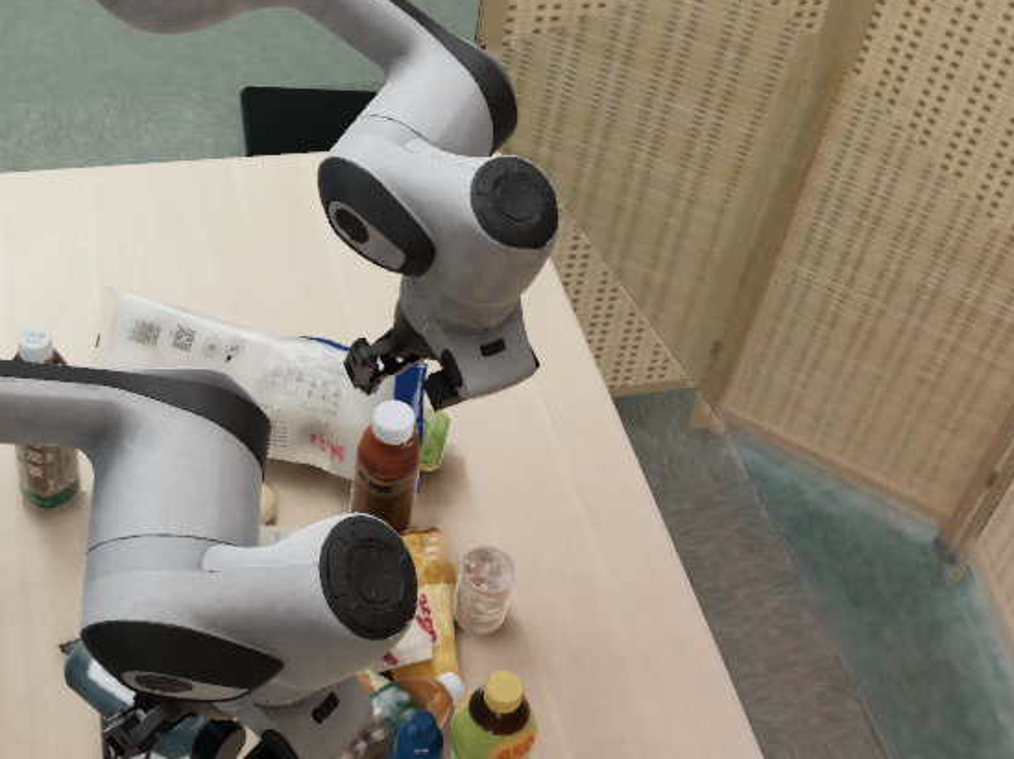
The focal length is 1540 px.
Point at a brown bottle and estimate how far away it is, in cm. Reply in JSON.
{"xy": [385, 495], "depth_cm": 146.8}
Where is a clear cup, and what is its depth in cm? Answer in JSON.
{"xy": [471, 604], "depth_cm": 144.3}
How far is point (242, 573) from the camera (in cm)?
82.1
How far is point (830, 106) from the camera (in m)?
2.223
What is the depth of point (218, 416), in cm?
86.1
